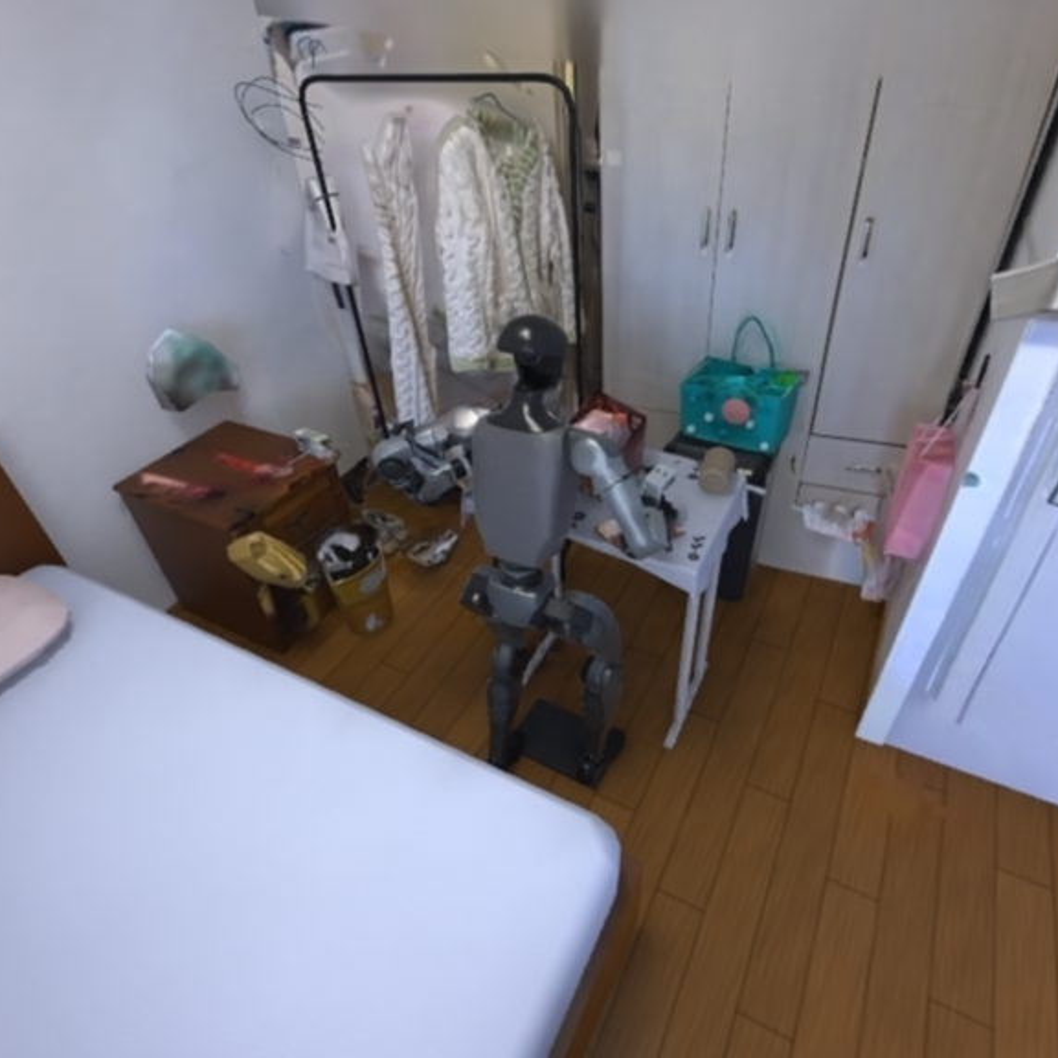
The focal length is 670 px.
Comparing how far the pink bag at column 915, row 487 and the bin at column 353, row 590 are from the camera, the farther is the bin.
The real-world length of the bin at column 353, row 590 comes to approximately 1.3 ft.
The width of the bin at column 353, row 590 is 0.6 ft.
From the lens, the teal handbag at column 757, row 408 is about 6.4 ft away.
